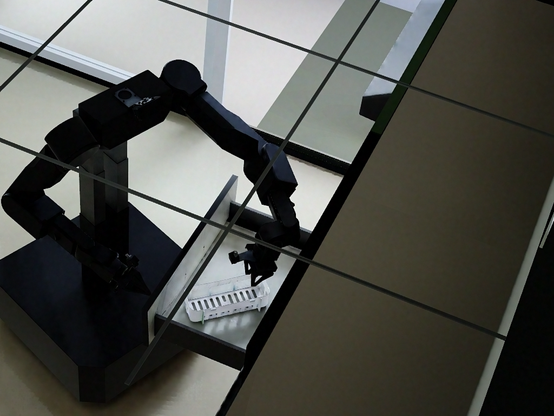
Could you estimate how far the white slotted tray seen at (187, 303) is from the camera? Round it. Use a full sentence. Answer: The camera sees the white slotted tray seen at (187, 303) at a depth of 3.2 metres.
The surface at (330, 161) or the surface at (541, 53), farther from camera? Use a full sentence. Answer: Between the surface at (330, 161) and the surface at (541, 53), the more distant from the lens is the surface at (330, 161).
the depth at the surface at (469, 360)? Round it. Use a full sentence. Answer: The estimated depth of the surface at (469, 360) from the camera is 1.4 metres.
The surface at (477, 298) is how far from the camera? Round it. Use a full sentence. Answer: Relative to the camera, the surface at (477, 298) sits at a depth of 1.4 metres.
